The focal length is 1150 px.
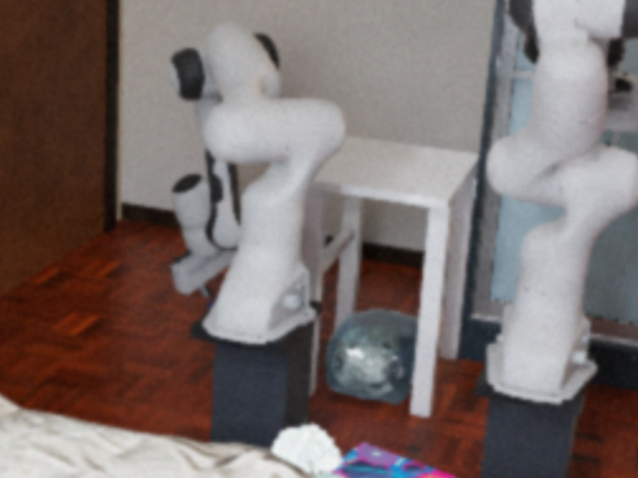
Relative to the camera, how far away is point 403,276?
11.353ft

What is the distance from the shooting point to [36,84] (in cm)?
311.6

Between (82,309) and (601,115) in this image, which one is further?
(82,309)

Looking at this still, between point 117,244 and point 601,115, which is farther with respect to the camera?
point 117,244

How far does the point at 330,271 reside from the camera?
346.4 centimetres

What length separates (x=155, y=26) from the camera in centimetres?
356.6

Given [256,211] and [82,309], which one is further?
[82,309]

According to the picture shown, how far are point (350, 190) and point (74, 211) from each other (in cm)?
125.0

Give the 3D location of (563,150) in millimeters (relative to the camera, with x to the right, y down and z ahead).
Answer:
(368, -133, 1715)

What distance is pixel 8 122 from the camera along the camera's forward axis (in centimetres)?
301.7

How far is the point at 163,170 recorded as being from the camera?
371.1cm

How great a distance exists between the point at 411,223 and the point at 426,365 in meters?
0.97

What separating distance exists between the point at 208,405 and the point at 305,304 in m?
0.64

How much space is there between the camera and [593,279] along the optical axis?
9.265ft

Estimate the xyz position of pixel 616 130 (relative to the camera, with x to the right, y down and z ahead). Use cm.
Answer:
(55.4, -20.2, 211.7)

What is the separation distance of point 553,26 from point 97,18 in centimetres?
206.2

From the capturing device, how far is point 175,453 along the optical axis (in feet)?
5.32
